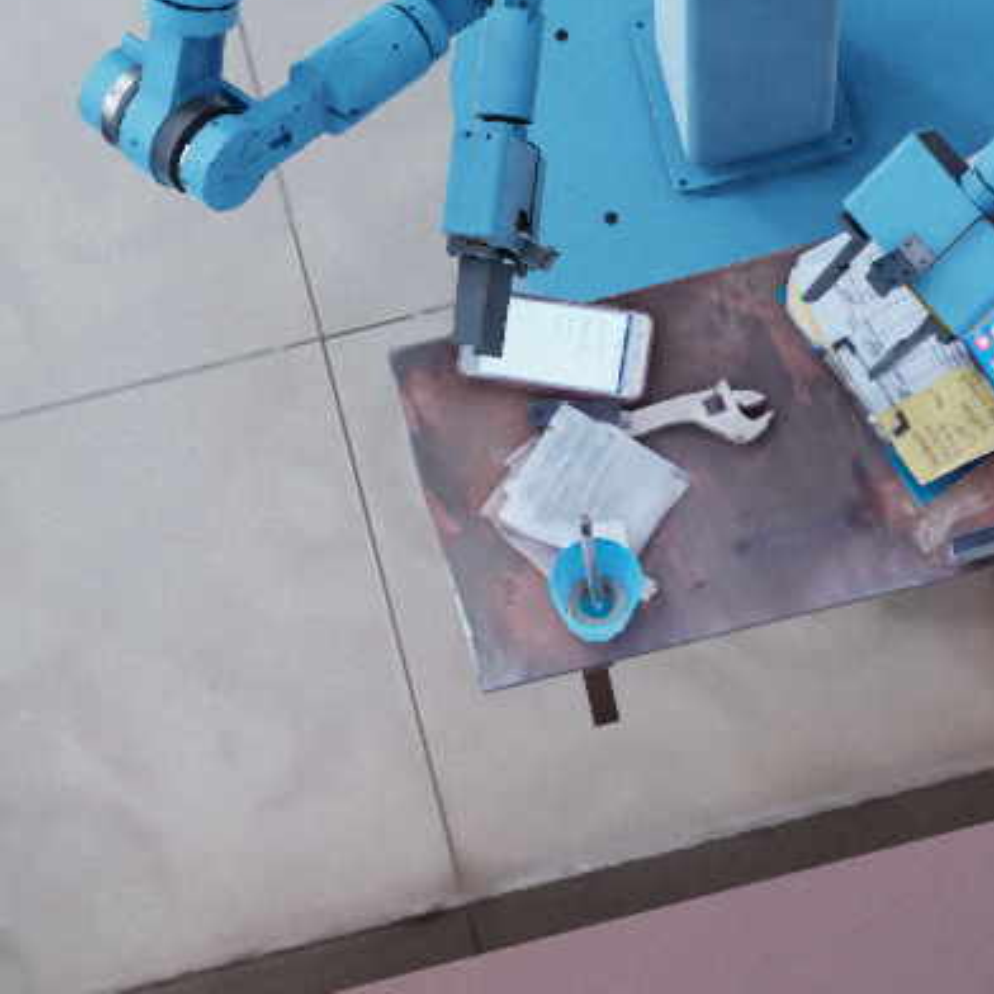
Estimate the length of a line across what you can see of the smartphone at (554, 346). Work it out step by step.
True span ≈ 7.9 cm
Edges: (548, 392), (562, 299)
Span in pixels = √((562 - 548)² + (392 - 299)²) = 94 px
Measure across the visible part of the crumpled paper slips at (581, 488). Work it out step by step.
True span ≈ 11.6 cm
Edges: (530, 455), (651, 533)
Span in pixels = √((651 - 530)² + (533 - 455)²) = 144 px
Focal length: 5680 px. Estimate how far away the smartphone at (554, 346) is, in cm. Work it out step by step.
Depth = focal length × true span / span in pixels = 5680 × 7.9 / 94 = 477.4 cm
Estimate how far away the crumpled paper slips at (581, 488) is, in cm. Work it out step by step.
Depth = focal length × true span / span in pixels = 5680 × 11.6 / 144 = 457.6 cm
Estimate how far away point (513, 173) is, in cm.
449.7
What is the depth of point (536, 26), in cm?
453.4
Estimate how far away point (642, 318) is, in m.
4.608
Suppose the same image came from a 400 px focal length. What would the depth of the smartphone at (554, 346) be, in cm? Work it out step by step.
Depth = focal length × true span / span in pixels = 400 × 7.9 / 94 = 33.6 cm
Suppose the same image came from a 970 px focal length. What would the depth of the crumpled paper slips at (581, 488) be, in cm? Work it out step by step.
Depth = focal length × true span / span in pixels = 970 × 11.6 / 144 = 78.1 cm
